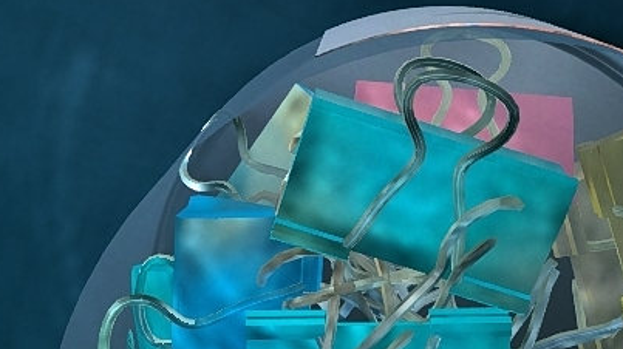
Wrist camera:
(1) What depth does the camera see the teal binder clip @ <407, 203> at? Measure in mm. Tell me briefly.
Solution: Depth: 155 millimeters.
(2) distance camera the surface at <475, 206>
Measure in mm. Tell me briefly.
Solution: 154 millimeters from the camera.
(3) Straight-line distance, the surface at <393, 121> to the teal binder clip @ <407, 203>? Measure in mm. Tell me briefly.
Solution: About 10 millimeters, straight-line.
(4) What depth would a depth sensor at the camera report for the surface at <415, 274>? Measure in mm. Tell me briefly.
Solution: Around 168 millimeters.
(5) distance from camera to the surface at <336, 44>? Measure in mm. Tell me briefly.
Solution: The surface at <336, 44> sits about 159 millimeters away.
